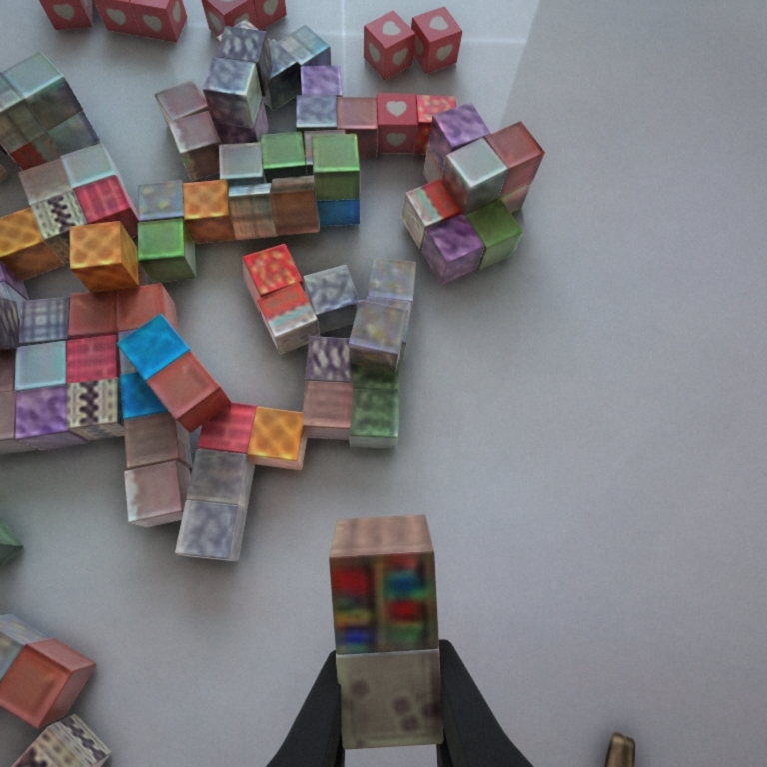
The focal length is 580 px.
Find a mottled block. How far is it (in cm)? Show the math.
Location: (382, 353)
Endpoints: (370, 366), (383, 304)
Apparent size = sqrt((383 - 370)^2 + (366 - 304)^2) = 63 px
Physical size: about 2.6 cm
Distance = focal length * physical size / apparent size = 580 * 2.6 / 63 = 23.9 cm
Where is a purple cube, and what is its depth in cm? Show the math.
Location: (455, 249)
Endpoints: (440, 222), (465, 273)
Apparent size = sqrt((465 - 440)^2 + (273 - 222)^2) = 57 px
Physical size: about 2.7 cm
Distance = focal length * physical size / apparent size = 580 * 2.7 / 57 = 27.5 cm
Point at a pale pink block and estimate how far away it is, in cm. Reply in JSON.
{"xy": [156, 501], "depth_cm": 22.4}
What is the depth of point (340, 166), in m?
0.252
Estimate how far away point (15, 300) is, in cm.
25.3
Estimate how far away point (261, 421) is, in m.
0.235
